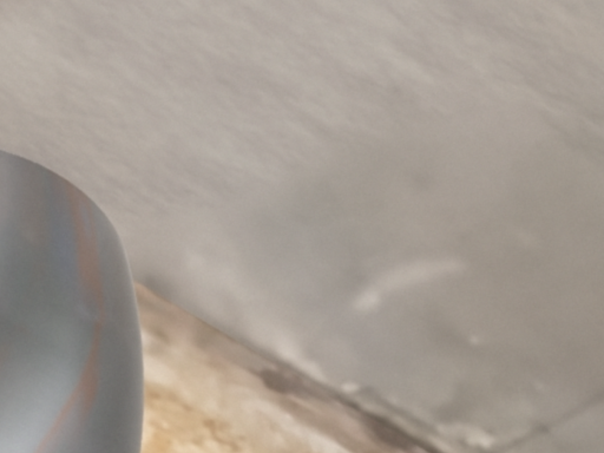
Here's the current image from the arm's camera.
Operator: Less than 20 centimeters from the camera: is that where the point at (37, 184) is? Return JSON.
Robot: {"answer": false}
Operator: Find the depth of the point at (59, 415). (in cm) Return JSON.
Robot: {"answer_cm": 22.9}
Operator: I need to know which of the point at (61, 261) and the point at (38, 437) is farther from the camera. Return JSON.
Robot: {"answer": "point at (61, 261)"}
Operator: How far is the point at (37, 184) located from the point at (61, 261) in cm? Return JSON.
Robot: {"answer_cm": 2.4}
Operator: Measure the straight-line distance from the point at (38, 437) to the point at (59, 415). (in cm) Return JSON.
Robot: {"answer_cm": 0.9}
